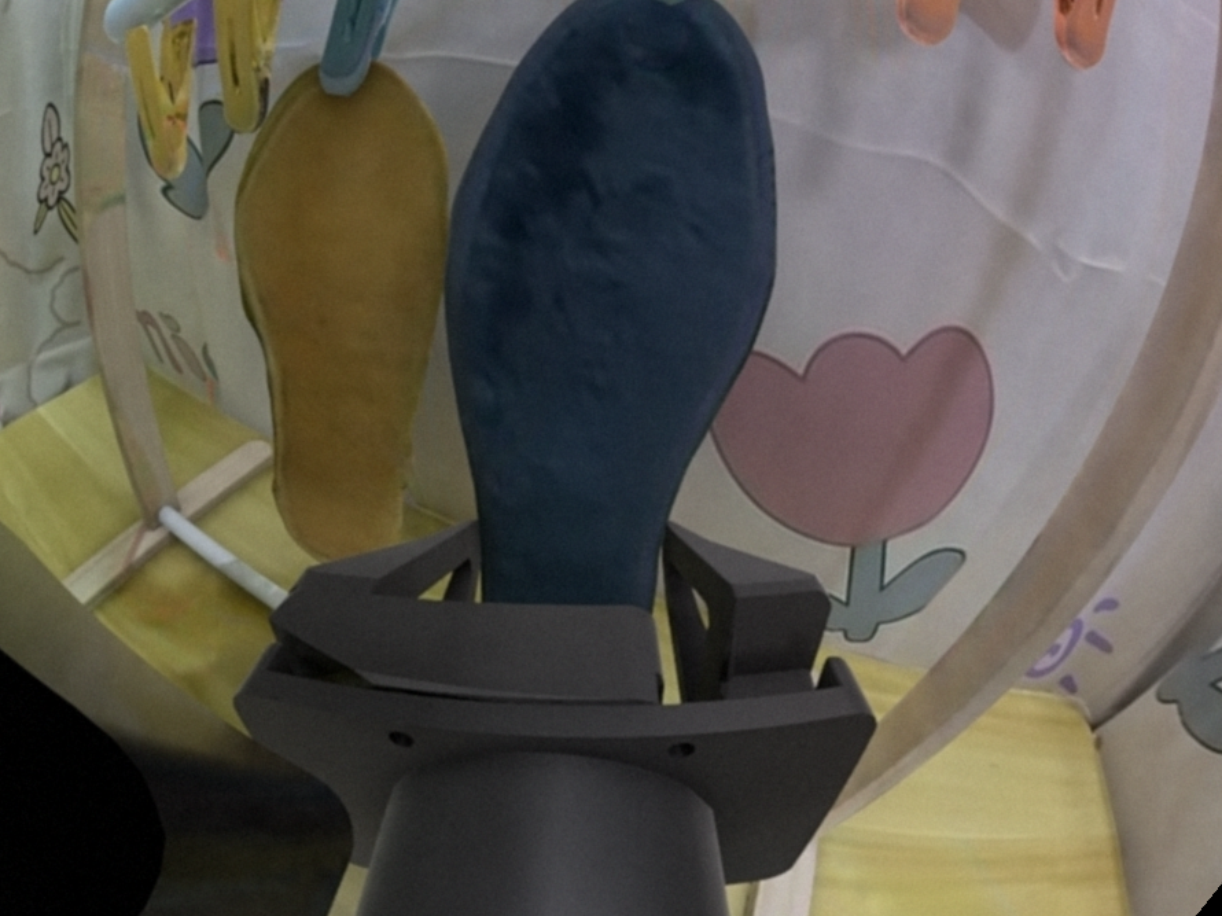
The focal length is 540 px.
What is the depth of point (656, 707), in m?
0.068
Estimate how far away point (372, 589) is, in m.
0.090
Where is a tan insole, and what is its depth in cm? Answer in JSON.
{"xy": [330, 247], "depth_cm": 14.7}
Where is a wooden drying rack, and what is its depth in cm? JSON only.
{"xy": [1149, 458], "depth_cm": 8.3}
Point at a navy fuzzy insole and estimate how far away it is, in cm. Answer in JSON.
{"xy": [556, 331], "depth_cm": 13.7}
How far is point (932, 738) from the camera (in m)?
0.137
